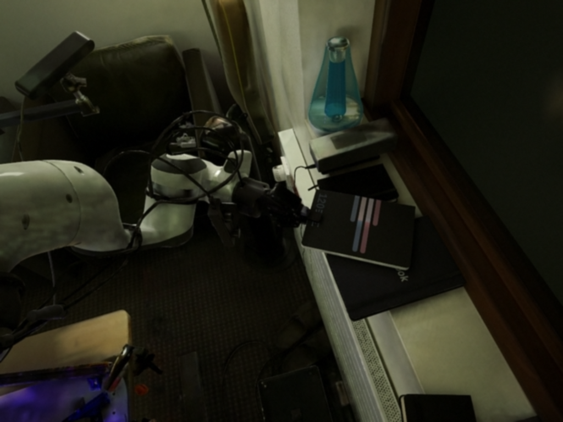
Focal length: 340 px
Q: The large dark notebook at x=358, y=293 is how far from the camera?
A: 0.577 m
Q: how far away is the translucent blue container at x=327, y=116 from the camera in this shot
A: 0.698 m
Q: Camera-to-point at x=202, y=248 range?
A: 1.901 m
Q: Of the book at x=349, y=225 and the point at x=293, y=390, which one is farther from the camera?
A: The point at x=293, y=390
